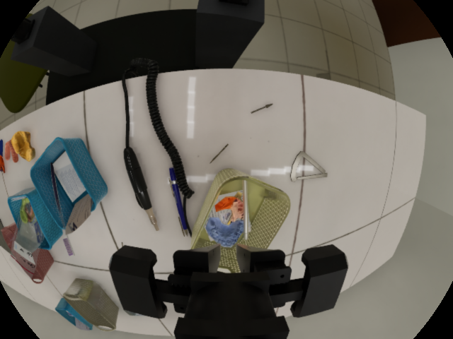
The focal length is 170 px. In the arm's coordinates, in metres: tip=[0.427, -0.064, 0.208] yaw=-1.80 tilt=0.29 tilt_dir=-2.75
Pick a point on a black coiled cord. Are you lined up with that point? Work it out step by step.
Black coiled cord: at (170, 149)
Going straight down, the gripper lands at: (215, 198)
Gap right in the image ≈ -0.076 m
Gap up in the image ≈ 0.099 m
Image right, in the arm's axes = (cos(yaw), sin(yaw)) = (cos(-1.80), sin(-1.80)) = (-0.227, -0.974)
Image up, in the arm's axes = (-sin(yaw), cos(yaw)) = (0.974, -0.227)
Move = gap right * image right + gap up * image up = -0.076 * (-0.227, -0.974) + 0.099 * (0.974, -0.227) = (0.114, 0.052) m
Target = tip + move = (0.427, -0.064) + (0.114, 0.052) = (0.541, -0.012) m
Length of the move = sqrt(0.114^2 + 0.052^2) = 0.125 m
Lined up (within 0.02 m)? 0.125 >= 0.02, so no
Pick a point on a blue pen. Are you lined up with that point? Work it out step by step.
Blue pen: at (173, 181)
Going straight down, the gripper lands at: (215, 198)
Gap right in the image ≈ -0.075 m
Gap up in the image ≈ 0.040 m
Image right, in the arm's axes = (cos(yaw), sin(yaw)) = (cos(-1.80), sin(-1.80)) = (-0.227, -0.974)
Image up, in the arm's axes = (-sin(yaw), cos(yaw)) = (0.974, -0.227)
Move = gap right * image right + gap up * image up = -0.075 * (-0.227, -0.974) + 0.040 * (0.974, -0.227) = (0.056, 0.064) m
Target = tip + move = (0.427, -0.064) + (0.056, 0.064) = (0.483, 0.000) m
Length of the move = sqrt(0.056^2 + 0.064^2) = 0.085 m
Lined up (within 0.02 m)? 0.085 >= 0.02, so no
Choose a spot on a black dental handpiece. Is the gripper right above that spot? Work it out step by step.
Black dental handpiece: at (129, 157)
Going straight down, the gripper lands at: (215, 198)
Gap right in the image ≈ -0.150 m
Gap up in the image ≈ 0.089 m
Image right, in the arm's axes = (cos(yaw), sin(yaw)) = (cos(-1.80), sin(-1.80)) = (-0.227, -0.974)
Image up, in the arm's axes = (-sin(yaw), cos(yaw)) = (0.974, -0.227)
Move = gap right * image right + gap up * image up = -0.150 * (-0.227, -0.974) + 0.089 * (0.974, -0.227) = (0.121, 0.126) m
Target = tip + move = (0.427, -0.064) + (0.121, 0.126) = (0.548, 0.062) m
Length of the move = sqrt(0.121^2 + 0.126^2) = 0.175 m
Lined up (within 0.02 m)? 0.175 >= 0.02, so no
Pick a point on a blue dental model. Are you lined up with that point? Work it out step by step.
Blue dental model: at (227, 234)
Going straight down, the gripper lands at: (215, 198)
Gap right in the image ≈ 0.022 m
Gap up in the image ≈ -0.072 m
Image right, in the arm's axes = (cos(yaw), sin(yaw)) = (cos(-1.80), sin(-1.80)) = (-0.227, -0.974)
Image up, in the arm's axes = (-sin(yaw), cos(yaw)) = (0.974, -0.227)
Move = gap right * image right + gap up * image up = 0.022 * (-0.227, -0.974) + (-0.072) * (0.974, -0.227) = (-0.075, -0.005) m
Target = tip + move = (0.427, -0.064) + (-0.075, -0.005) = (0.352, -0.069) m
Length of the move = sqrt((-0.075)^2 + (-0.005)^2) = 0.075 m
Lined up (within 0.02 m)? 0.075 >= 0.02, so no
